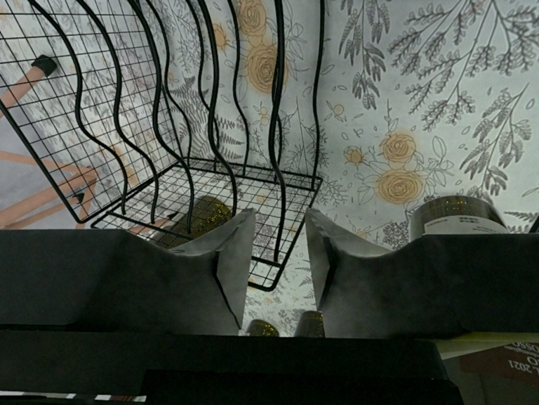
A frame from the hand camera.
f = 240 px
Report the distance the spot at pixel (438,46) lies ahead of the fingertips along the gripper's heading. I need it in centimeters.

11.2 centimetres.

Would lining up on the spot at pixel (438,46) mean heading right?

Yep.

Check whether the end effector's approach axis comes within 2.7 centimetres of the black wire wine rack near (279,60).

Nope.

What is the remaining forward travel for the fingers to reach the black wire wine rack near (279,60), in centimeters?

4.3 centimetres.

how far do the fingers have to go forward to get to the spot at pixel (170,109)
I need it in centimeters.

18.6 centimetres.

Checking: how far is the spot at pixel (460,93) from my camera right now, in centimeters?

18.0 centimetres.

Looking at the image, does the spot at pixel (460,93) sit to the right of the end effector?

Yep.

